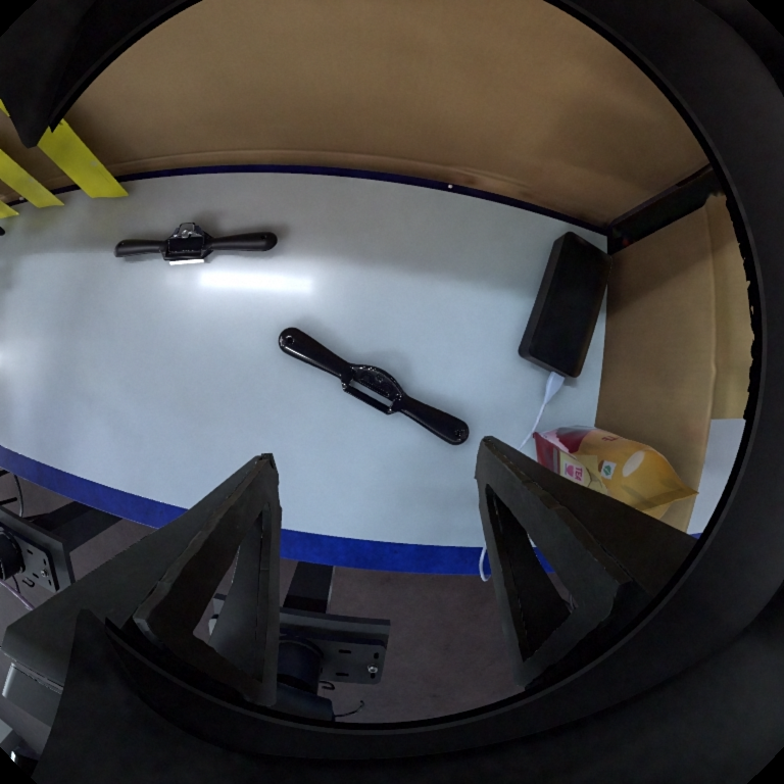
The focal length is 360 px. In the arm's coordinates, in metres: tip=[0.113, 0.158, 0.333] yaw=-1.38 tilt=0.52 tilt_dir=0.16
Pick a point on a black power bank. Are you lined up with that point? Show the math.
Black power bank: at (551, 329)
Where the gripper would land: (370, 399)
Error right in the image ≈ 0.179 m
Error up in the image ≈ 0.058 m
Image right, in the arm's axes = (cos(yaw), sin(yaw)) = (cos(-1.38), sin(-1.38)) = (0.190, -0.982)
Image up, in the arm's axes = (-sin(yaw), cos(yaw)) = (0.982, 0.190)
Move = error right × image right + error up × image up = 0.179 × (0.190, -0.982) + 0.058 × (0.982, 0.190) = (0.091, -0.165) m
Goal = tip + move = (0.113, 0.158) + (0.091, -0.165) = (0.204, -0.007) m
Distance to move = √(0.091² + (-0.165)²) = 0.188 m
Lined up (within 0.02 m)? 0.188 ≥ 0.02, so no
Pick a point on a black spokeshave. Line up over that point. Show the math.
Black spokeshave: at (190, 242)
Where the gripper would land: (370, 399)
Error right in the image ≈ -0.180 m
Error up in the image ≈ 0.180 m
Image right, in the arm's axes = (cos(yaw), sin(yaw)) = (cos(-1.38), sin(-1.38)) = (0.190, -0.982)
Image up, in the arm's axes = (-sin(yaw), cos(yaw)) = (0.982, 0.190)
Move = error right × image right + error up × image up = -0.180 × (0.190, -0.982) + 0.180 × (0.982, 0.190) = (0.143, 0.211) m
Goal = tip + move = (0.113, 0.158) + (0.143, 0.211) = (0.256, 0.369) m
Distance to move = √(0.143² + 0.211²) = 0.255 m
Lined up to begin with (within 0.02 m)? 0.255 ≥ 0.02, so no
